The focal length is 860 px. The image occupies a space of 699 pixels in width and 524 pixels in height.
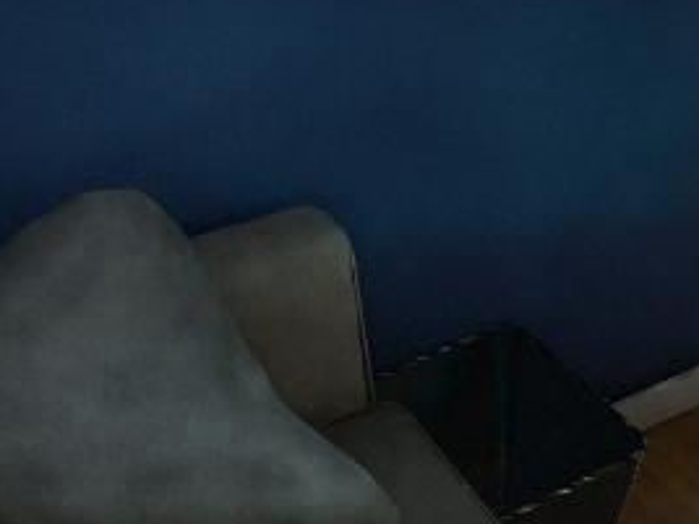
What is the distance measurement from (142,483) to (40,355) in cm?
10.3

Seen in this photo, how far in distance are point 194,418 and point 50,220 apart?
0.20 m

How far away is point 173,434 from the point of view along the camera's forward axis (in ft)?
1.75

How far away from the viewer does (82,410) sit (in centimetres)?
51.9

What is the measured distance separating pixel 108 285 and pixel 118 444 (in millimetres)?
123

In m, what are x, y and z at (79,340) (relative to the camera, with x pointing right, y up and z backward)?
(-0.175, -0.050, -0.551)

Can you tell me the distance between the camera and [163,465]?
1.715 ft

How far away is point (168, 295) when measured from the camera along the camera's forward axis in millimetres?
614

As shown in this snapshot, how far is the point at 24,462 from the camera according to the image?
49.7 cm

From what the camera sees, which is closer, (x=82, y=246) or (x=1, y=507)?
(x=1, y=507)

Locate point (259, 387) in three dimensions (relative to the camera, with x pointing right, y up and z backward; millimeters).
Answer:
(-65, -91, -620)

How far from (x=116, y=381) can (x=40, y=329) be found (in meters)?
0.06

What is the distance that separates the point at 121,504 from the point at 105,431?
46 mm

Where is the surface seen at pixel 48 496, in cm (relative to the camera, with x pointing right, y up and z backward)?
(-18.0, -14.0, -49.8)

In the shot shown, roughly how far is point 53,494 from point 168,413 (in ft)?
0.28

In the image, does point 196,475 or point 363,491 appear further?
point 363,491

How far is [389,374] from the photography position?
42.08 inches

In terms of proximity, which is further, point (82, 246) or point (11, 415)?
point (82, 246)

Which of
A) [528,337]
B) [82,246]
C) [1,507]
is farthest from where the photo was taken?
[528,337]

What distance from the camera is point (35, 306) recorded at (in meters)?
0.56

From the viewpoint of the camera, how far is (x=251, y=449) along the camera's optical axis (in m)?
0.55

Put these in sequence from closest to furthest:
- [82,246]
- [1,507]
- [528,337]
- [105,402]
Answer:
1. [1,507]
2. [105,402]
3. [82,246]
4. [528,337]

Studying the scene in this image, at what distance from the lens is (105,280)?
1.950ft
